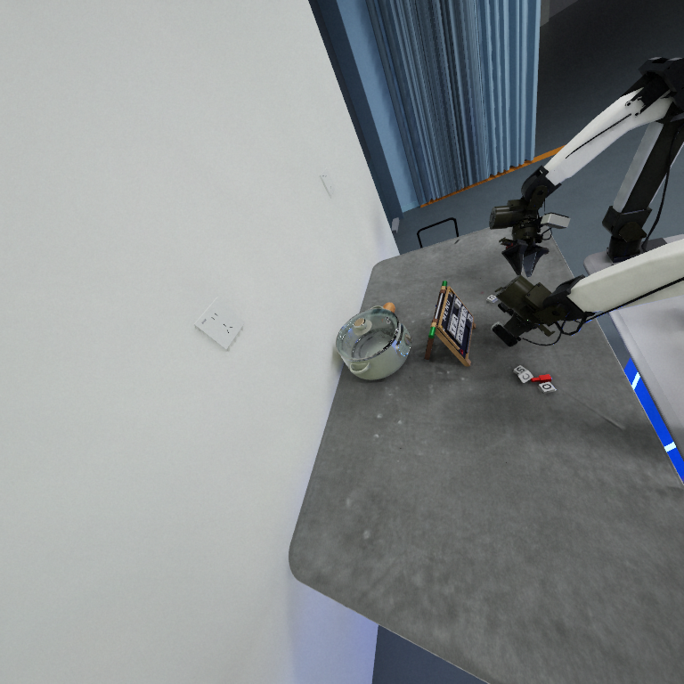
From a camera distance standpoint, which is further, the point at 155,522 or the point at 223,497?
the point at 223,497

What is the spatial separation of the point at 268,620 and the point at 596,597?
658mm

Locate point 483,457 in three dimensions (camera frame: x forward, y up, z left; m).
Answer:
(0.558, -0.272, -0.333)

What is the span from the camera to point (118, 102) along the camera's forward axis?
0.424 metres

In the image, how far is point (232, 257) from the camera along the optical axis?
58.8 centimetres

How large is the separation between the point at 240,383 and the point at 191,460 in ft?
0.575

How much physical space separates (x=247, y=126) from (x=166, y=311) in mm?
607

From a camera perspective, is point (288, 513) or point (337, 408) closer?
point (288, 513)

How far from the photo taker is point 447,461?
58.6 cm

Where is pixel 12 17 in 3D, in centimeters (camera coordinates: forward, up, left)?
(33.1, 45.5, 46.1)

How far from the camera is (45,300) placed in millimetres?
328

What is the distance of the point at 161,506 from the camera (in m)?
0.412

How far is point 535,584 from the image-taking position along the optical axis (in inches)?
16.11

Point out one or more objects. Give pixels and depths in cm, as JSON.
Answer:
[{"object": "green electric pot", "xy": [381, 367], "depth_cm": 77.2}, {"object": "panel", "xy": [453, 326], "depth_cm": 66.8}]

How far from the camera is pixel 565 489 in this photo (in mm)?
464

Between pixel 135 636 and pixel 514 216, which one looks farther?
pixel 514 216

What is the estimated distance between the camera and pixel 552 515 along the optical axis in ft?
1.478

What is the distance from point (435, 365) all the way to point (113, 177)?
86.8 centimetres
